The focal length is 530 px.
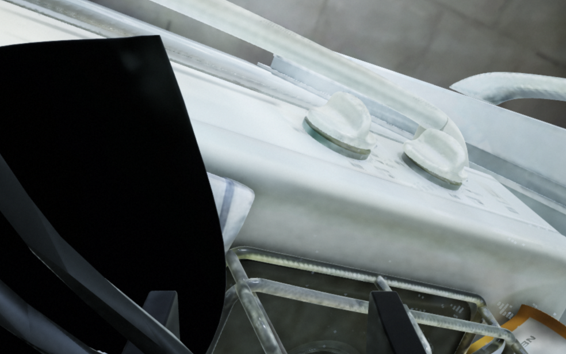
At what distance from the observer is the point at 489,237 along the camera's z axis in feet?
1.159

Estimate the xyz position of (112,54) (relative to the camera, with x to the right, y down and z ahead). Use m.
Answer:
(-0.064, -0.046, 0.201)

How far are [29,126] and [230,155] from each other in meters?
0.097

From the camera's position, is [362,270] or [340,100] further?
[340,100]

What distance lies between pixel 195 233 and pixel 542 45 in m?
1.538

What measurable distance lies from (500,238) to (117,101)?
0.882 ft

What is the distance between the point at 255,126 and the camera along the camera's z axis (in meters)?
0.323

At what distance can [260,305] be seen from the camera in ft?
0.893

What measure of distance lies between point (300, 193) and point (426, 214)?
9.1 centimetres

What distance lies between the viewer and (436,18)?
135.0 cm

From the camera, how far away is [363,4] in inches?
49.74

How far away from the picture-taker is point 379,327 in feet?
0.427

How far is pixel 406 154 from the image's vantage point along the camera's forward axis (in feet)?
1.321

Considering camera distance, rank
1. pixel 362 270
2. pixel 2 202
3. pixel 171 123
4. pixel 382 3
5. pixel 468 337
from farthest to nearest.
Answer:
pixel 382 3
pixel 468 337
pixel 362 270
pixel 171 123
pixel 2 202

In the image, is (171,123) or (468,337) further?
(468,337)

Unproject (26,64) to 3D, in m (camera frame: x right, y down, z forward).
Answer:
(-0.092, -0.040, 0.192)

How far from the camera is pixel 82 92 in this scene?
20.0 cm
